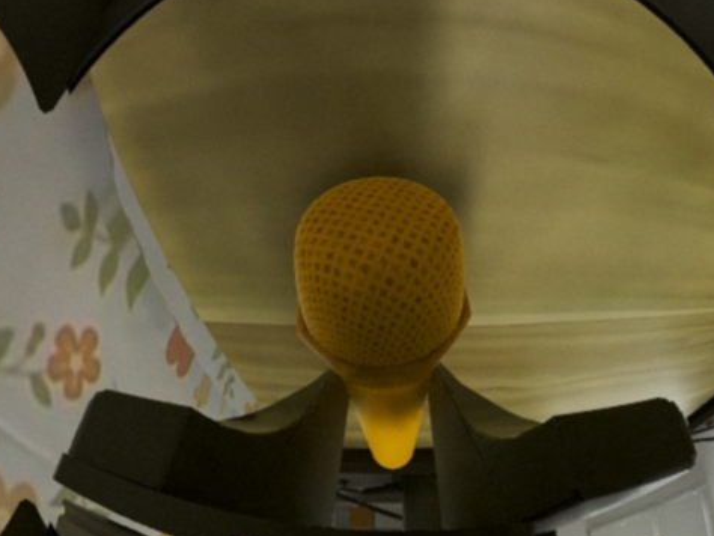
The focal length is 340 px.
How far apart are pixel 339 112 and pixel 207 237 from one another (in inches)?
2.65

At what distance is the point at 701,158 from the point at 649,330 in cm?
11.2

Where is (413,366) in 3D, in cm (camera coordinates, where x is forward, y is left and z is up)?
(8.0, -1.3, -2.4)

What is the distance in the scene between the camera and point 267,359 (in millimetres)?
175

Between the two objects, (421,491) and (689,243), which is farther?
(421,491)

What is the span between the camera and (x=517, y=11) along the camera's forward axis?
0.061 metres

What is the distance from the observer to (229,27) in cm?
7.0

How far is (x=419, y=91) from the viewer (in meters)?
0.080

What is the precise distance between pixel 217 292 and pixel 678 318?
0.806ft

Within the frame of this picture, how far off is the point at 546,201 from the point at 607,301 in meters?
0.073

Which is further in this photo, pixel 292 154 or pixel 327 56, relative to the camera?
pixel 292 154

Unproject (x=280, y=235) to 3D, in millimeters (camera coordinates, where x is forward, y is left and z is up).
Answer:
(117, 26, 11)

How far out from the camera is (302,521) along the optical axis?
0.071 m

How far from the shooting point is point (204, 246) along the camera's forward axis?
0.401ft

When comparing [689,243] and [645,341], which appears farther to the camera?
[645,341]

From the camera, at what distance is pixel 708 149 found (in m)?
0.071

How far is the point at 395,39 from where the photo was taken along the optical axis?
0.071m
